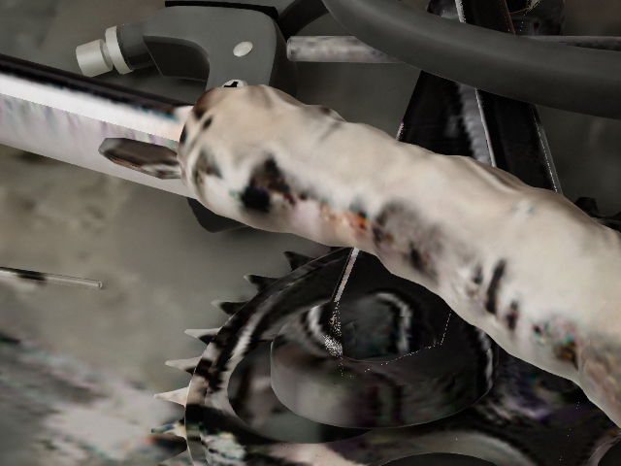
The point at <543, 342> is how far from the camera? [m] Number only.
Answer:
0.495
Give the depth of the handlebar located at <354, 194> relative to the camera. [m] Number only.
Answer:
0.529
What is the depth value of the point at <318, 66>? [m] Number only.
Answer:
0.684
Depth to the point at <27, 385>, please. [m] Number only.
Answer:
0.596
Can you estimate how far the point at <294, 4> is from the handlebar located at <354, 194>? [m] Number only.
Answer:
0.142
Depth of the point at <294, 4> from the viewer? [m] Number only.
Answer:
0.659
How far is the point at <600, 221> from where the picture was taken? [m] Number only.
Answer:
0.617
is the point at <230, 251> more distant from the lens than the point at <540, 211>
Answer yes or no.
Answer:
Yes
